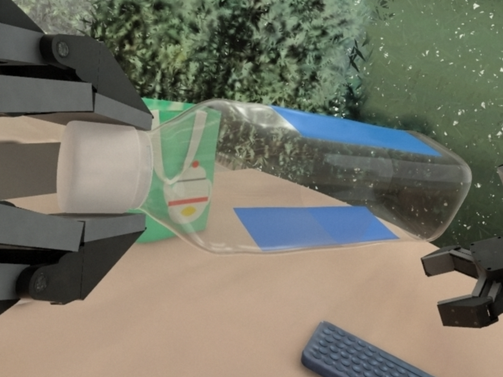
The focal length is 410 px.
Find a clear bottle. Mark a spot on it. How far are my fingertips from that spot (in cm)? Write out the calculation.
Where the fingertips would meet: pixel (114, 171), depth ~ 15.5 cm
Clear bottle: pixel (226, 175), depth ~ 14.4 cm
Ahead = object depth - fingertip depth = 14.4 - 15.5 = -1.1 cm
Right of the fingertips ~ 4.5 cm
Down from the fingertips ~ 0.1 cm
Total distance = sqrt(ahead**2 + right**2 + down**2) = sqrt((-1.1)**2 + 4.5**2 + 0.1**2) = 4.6 cm
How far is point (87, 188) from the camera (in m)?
0.13
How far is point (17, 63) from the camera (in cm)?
10.3
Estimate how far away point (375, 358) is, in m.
0.64
